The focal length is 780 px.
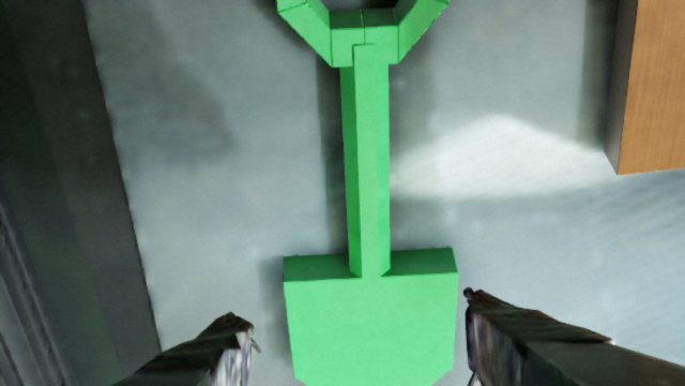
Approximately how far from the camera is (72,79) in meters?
0.203

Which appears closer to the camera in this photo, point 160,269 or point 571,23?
point 571,23

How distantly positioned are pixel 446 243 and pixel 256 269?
0.195 ft

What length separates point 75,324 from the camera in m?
0.256

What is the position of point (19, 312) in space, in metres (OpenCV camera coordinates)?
(-0.094, 0.035, 0.226)

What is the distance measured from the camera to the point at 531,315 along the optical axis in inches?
5.24

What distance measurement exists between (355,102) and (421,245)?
2.47 inches

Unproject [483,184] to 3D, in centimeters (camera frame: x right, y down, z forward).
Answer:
(4.1, -0.2, 22.7)

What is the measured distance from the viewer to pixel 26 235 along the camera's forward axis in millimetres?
233

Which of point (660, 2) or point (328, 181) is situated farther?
point (328, 181)

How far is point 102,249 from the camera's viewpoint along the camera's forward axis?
237 mm

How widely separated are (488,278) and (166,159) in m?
0.107

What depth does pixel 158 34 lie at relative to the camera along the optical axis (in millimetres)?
194

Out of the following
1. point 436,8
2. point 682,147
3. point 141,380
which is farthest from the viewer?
point 682,147

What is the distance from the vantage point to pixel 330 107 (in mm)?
209

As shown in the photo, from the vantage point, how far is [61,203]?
227 mm

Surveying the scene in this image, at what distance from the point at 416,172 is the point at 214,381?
0.116 metres
